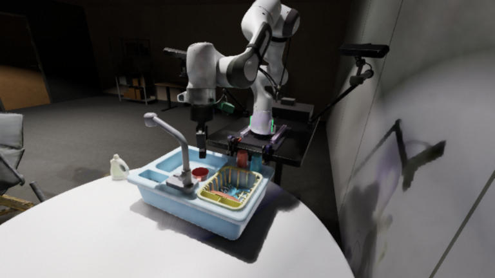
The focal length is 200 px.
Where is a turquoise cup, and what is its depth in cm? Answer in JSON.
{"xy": [256, 161], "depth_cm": 63.7}
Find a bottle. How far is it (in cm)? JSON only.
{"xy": [119, 165], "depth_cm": 73.0}
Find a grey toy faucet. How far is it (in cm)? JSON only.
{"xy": [183, 185], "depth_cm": 55.2}
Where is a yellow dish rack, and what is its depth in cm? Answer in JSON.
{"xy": [233, 205], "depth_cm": 52.0}
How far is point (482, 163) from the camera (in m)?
0.554
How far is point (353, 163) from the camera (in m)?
1.862
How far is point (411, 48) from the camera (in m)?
1.097
